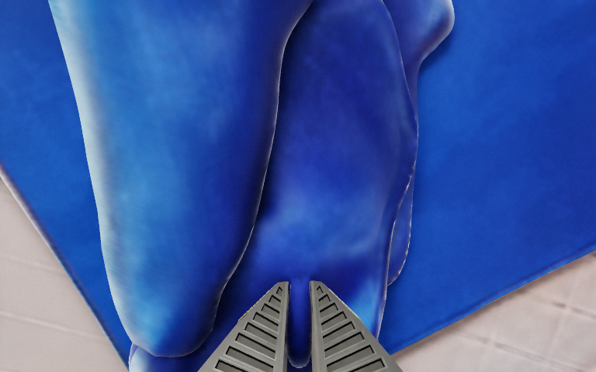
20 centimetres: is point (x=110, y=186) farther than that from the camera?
No.
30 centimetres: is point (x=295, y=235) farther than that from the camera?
No.
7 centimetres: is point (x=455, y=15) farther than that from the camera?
Yes.
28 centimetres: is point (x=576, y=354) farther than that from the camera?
No.
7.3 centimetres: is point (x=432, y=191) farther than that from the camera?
Yes.
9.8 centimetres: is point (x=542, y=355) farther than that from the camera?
Yes.
